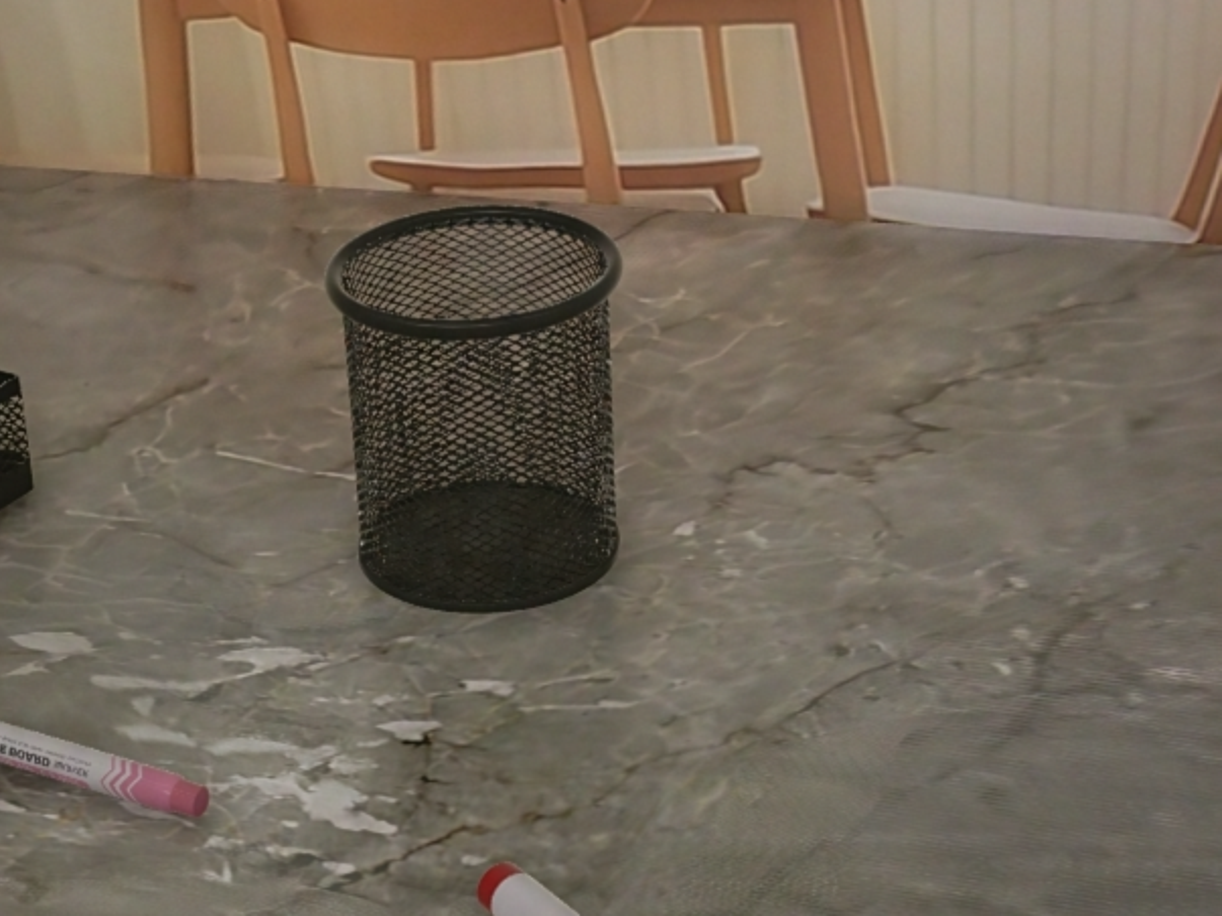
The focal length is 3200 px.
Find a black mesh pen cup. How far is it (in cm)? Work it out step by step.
Position in the image: (552, 525)
Edge pixels: (474, 205), (474, 614)
Apparent span = 614 − 205 = 409 px
True span ≈ 12.8 cm
Depth = focal length × true span / apparent span = 3200 × 12.8 / 409 = 100.1 cm
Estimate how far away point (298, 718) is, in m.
0.913
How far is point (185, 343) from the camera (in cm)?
115.3
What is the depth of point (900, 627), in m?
0.942
